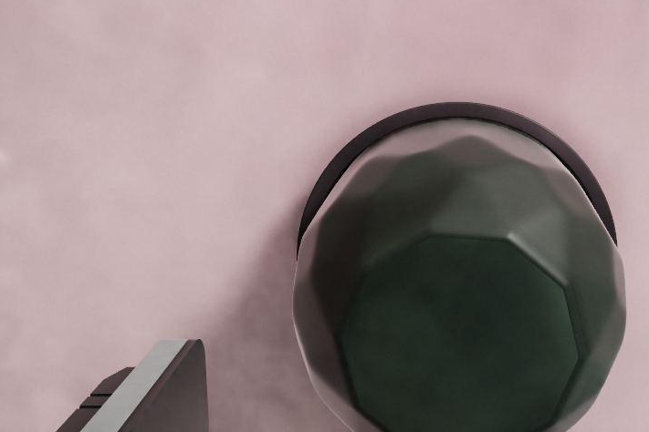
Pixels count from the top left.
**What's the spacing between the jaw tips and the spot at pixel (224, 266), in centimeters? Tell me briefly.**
From the end effector fingertips to the spot at pixel (224, 266) it is 9.7 centimeters.

